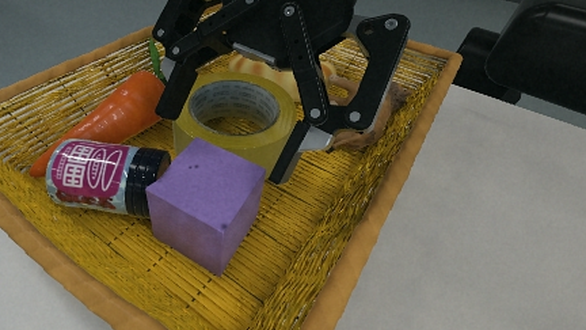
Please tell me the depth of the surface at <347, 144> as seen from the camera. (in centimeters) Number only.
33.4
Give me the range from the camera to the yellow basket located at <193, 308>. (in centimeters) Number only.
21.4
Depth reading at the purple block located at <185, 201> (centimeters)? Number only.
19.4
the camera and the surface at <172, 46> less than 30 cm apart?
Yes
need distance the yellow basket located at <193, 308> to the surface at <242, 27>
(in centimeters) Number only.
18.0
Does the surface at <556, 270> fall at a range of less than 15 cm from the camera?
No
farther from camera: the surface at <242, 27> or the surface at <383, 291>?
surface at <383, 291>
